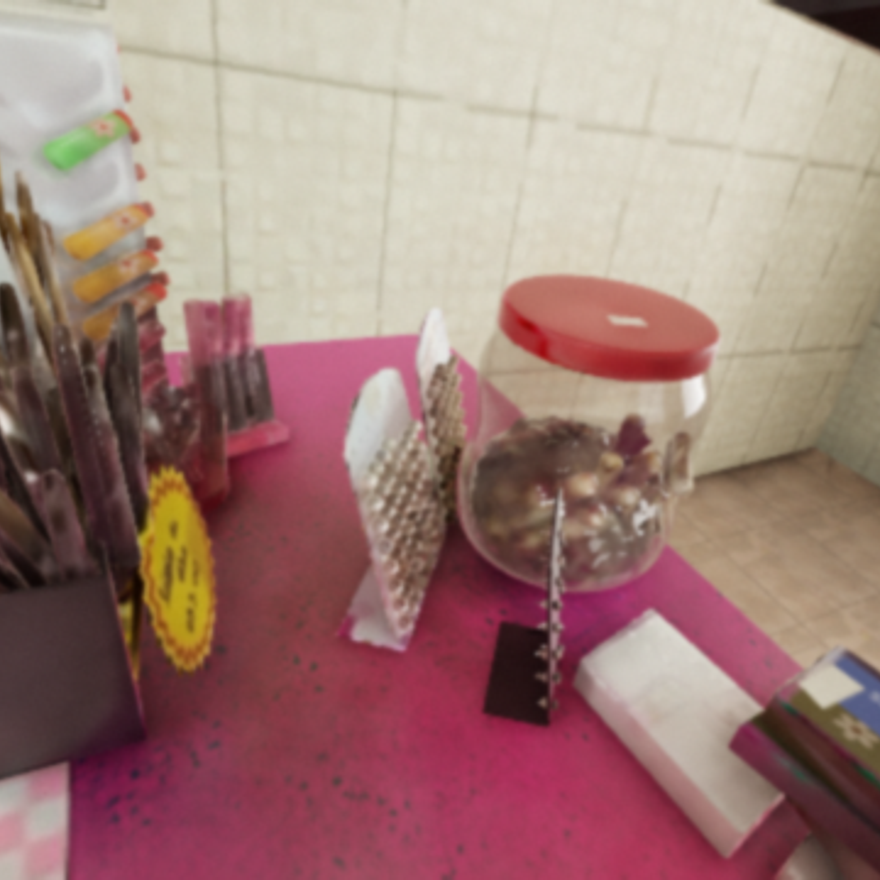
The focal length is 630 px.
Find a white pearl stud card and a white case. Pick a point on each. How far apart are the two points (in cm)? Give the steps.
White pearl stud card: pixel (409, 548), depth: about 33.7 cm
White case: pixel (649, 661), depth: about 31.1 cm
Difference in the image plane: about 13.2 cm
Depth difference = 33.7 - 31.1 = 2.6 cm
Total distance = sqrt(difference in the image plane^2 + depth difference^2) = sqrt(13.2^2 + 2.6^2) = 13.5 cm
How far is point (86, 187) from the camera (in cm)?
36.5
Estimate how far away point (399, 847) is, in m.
0.243
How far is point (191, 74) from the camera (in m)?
1.054
